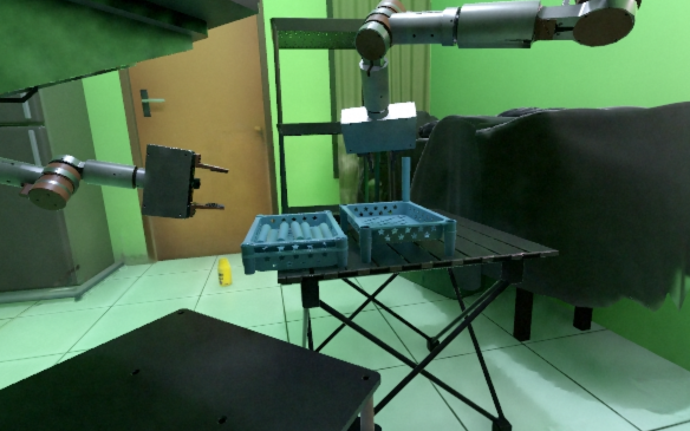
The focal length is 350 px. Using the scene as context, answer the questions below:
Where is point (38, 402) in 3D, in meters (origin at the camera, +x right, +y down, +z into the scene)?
(-0.415, 0.253, 0.460)

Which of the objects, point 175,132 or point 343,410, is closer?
point 343,410

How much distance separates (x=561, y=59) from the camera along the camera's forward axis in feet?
4.607

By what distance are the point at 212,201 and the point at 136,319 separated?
38.65 inches

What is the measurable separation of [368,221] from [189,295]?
127.0 cm

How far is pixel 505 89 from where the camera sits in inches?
68.26

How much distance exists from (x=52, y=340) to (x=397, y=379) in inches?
52.73

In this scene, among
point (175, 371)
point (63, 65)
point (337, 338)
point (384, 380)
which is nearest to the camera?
point (63, 65)

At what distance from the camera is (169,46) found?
36.8 centimetres

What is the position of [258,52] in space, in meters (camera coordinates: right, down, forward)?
(-0.554, -1.037, 2.209)

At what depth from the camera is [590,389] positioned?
38.86 inches

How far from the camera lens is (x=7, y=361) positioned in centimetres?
120.5

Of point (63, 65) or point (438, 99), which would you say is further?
point (438, 99)

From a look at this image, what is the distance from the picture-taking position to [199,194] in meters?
2.279

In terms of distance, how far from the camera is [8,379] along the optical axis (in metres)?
1.107

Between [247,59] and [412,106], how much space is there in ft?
6.156

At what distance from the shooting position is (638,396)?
3.132 feet
